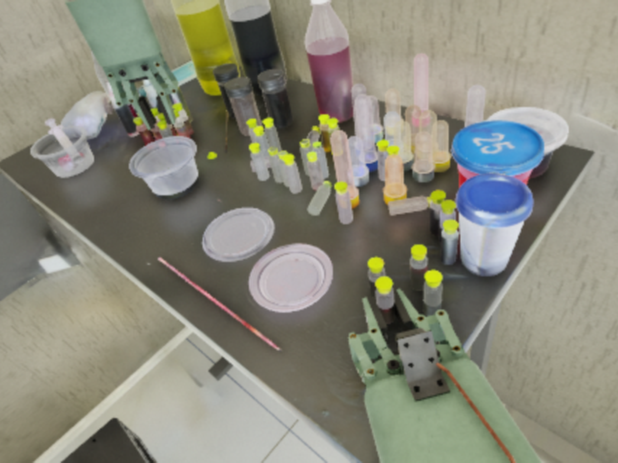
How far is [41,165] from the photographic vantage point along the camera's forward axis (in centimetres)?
84.2

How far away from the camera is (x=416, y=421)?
30.5cm

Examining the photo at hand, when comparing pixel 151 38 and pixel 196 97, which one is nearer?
pixel 151 38

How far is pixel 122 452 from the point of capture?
3.186 ft

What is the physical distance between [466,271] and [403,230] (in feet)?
0.321

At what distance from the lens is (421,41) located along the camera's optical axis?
675 mm

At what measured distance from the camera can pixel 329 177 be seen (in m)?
0.662

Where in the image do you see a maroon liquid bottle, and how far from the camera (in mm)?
[332, 47], 668 mm

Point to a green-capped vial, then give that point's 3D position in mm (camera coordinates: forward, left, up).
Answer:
[446, 252], at (489, -155, -24)

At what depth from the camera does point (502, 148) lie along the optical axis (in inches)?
19.19

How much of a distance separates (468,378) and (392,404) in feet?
0.199

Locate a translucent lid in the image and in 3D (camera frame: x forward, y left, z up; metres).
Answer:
[233, 239], at (0.599, 0.102, -0.011)

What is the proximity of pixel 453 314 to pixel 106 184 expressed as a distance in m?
0.604

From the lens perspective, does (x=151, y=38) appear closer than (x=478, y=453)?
No

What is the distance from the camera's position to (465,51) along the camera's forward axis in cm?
63.8

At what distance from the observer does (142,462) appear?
3.107 feet

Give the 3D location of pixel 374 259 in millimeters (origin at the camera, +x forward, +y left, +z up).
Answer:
(452, -68, -29)

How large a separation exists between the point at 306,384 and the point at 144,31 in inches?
21.18

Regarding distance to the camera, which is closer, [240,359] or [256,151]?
[240,359]

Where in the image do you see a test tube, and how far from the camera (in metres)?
(394, 190), 0.572 metres

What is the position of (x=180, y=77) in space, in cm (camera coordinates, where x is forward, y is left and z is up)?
(102.3, 29.8, 35.7)
